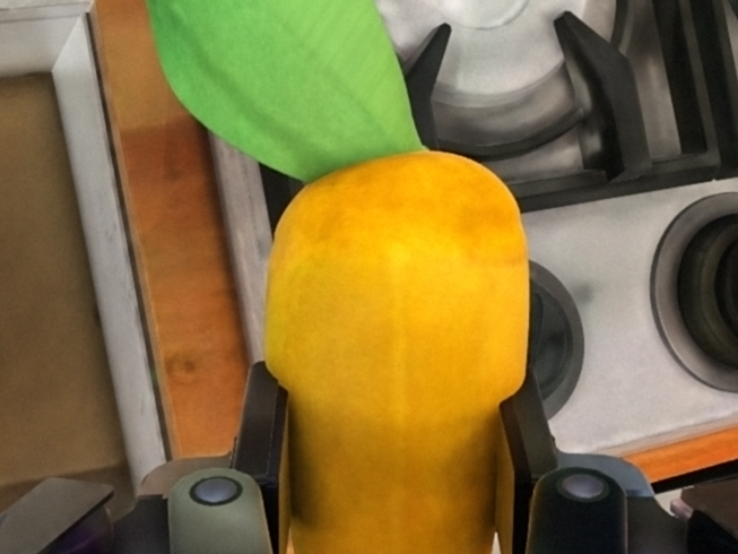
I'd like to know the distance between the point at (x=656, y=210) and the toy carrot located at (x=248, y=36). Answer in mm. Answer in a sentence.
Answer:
distance from the point at (x=656, y=210) to the toy carrot located at (x=248, y=36) is roughly 201 millimeters
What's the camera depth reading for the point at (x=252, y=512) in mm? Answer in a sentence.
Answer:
The distance from the camera to the point at (x=252, y=512) is 150 millimeters.
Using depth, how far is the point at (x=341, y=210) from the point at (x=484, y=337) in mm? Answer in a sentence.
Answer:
The estimated distance from the point at (x=484, y=337) to the point at (x=341, y=210) is 28 millimeters.
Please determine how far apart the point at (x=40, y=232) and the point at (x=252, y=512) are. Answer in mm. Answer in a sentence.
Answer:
The distance from the point at (x=40, y=232) to the point at (x=252, y=512) is 263 millimeters.
